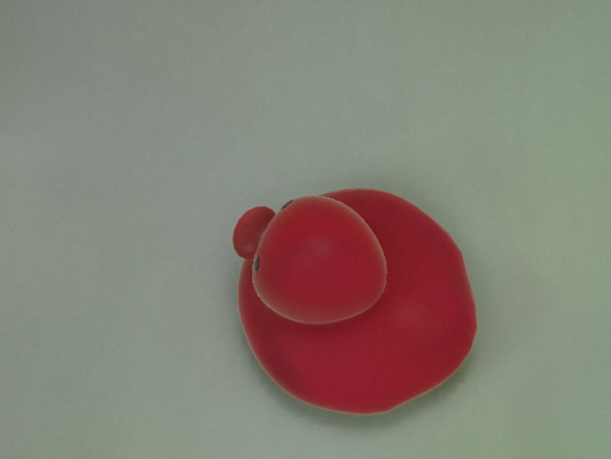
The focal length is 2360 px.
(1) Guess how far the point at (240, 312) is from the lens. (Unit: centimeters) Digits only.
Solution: 51.4
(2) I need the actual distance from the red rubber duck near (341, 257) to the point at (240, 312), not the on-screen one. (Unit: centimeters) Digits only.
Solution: 4.4
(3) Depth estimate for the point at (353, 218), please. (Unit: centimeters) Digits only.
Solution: 48.5
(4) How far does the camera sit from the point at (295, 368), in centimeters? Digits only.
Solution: 50.3
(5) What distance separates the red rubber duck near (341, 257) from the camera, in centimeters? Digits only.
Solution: 47.8
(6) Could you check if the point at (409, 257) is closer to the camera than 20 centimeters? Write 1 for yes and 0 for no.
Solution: 0
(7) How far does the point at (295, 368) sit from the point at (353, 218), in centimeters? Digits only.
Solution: 3.9
